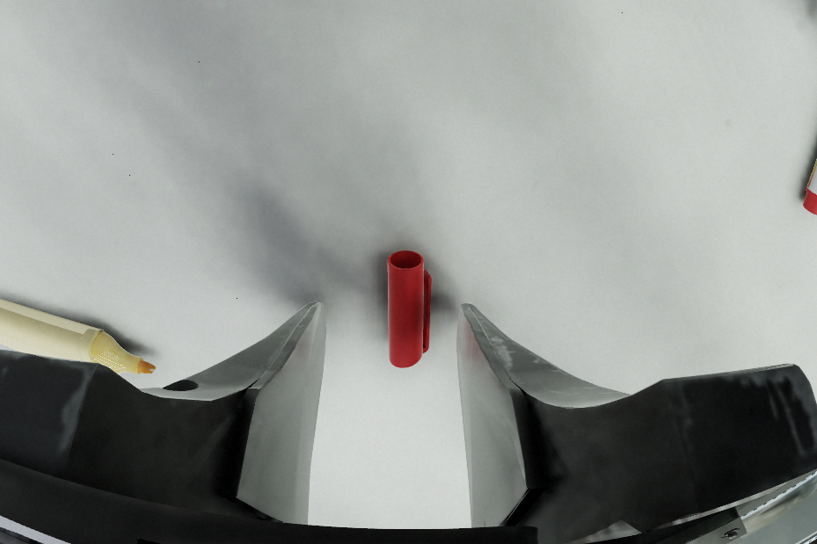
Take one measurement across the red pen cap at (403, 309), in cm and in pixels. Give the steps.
Actual size ≈ 1.4 cm
Opposite edges: (388, 309), (430, 309)
Size in pixels = 430 − 388 = 42 px
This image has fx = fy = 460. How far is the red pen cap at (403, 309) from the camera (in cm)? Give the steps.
Depth = focal length × actual size / size in pixels = 460 × 1.4 / 42 = 15.3 cm
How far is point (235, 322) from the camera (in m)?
0.161
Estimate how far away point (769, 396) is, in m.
0.034
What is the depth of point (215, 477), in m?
0.061
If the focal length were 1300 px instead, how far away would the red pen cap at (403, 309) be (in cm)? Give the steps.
Depth = focal length × actual size / size in pixels = 1300 × 1.4 / 42 = 43.3 cm
